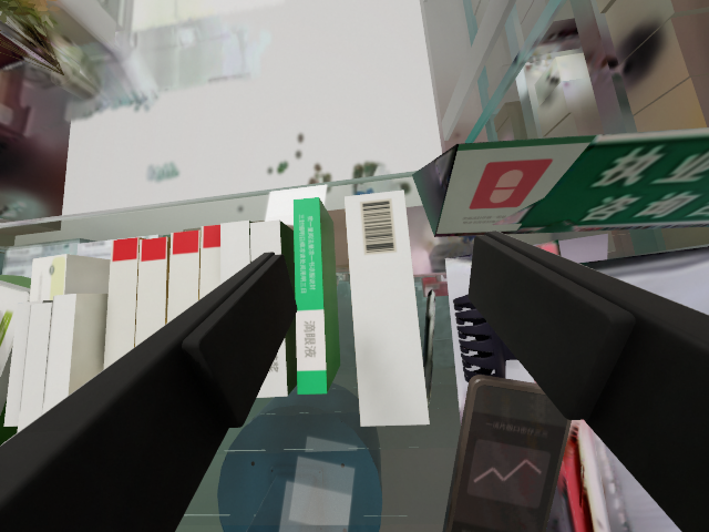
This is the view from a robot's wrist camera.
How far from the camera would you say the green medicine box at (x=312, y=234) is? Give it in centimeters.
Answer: 17.1 cm
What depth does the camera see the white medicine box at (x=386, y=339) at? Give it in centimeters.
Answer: 12.2 cm
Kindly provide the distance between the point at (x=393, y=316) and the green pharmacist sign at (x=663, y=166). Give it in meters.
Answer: 0.209 m
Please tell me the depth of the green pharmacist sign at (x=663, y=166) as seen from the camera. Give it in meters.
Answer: 0.147 m
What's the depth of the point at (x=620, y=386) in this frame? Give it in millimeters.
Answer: 32 mm
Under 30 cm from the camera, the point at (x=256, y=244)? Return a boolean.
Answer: True
